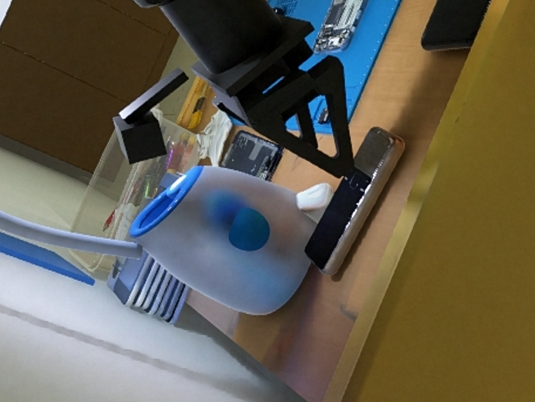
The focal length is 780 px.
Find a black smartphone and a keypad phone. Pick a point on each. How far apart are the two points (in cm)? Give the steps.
Black smartphone: pixel (469, 5), depth ≈ 53.0 cm
Keypad phone: pixel (365, 188), depth ≈ 54.4 cm
Offset in the image plane ≈ 14.2 cm
Depth offset = 54.4 − 53.0 = 1.4 cm
Distance = √(offset in the image plane² + depth offset²) = √(14.2² + 1.4²) = 14.3 cm
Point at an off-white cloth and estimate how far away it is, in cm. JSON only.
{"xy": [212, 129], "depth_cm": 88.0}
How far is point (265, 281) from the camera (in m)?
0.581
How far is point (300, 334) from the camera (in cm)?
56.3
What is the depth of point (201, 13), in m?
0.467
